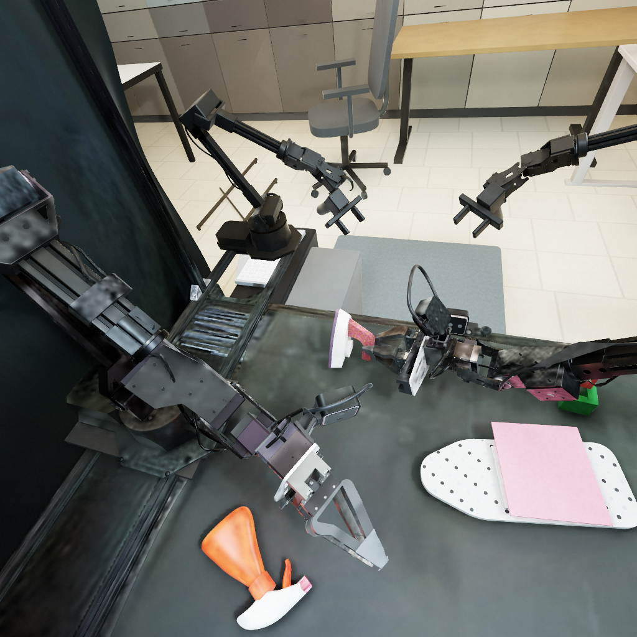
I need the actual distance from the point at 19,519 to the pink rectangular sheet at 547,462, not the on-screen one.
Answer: Around 33 in.
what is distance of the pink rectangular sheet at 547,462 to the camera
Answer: Around 20 in.
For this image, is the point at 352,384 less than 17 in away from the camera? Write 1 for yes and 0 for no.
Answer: 0
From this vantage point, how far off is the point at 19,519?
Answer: Around 23 in.
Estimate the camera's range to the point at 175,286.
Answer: Around 33 in.
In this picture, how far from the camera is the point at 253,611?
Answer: Around 17 in.
